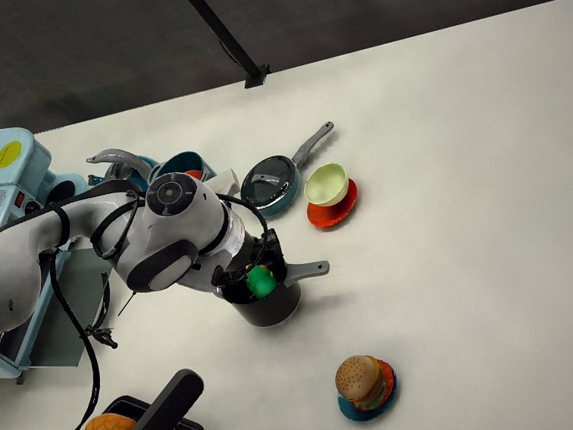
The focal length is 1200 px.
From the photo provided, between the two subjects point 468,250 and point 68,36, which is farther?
point 68,36

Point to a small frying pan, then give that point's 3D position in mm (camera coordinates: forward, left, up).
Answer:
(317, 136), at (2103, -55, 137)

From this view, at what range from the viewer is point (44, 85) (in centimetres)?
321.4

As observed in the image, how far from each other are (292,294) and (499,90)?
0.475 m

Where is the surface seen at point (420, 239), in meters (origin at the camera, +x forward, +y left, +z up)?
(1.880, -0.210, -0.038)

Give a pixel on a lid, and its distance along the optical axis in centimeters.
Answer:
[269, 189], 208.0 centimeters

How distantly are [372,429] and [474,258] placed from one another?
0.982 ft

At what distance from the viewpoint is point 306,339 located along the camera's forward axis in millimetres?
1897

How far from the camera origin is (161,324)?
2.101 metres

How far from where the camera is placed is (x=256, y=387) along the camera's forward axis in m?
1.901

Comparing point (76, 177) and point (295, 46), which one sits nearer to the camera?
point (76, 177)

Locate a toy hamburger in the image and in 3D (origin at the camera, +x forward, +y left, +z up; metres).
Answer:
(359, 373), at (1.714, -0.105, -0.227)

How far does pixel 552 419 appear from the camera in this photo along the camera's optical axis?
1.588 meters

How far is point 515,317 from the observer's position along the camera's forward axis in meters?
1.705

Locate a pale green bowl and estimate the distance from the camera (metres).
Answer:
[322,186], 2.038 metres

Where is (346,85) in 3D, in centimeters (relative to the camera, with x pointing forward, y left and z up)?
(217.3, -10.9, 23.5)

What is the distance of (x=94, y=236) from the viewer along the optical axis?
1.695 metres

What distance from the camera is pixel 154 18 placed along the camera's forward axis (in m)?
2.928

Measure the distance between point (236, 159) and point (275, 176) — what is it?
0.164 meters

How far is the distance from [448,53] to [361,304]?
491 millimetres

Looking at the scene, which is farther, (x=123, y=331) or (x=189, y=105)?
(x=189, y=105)
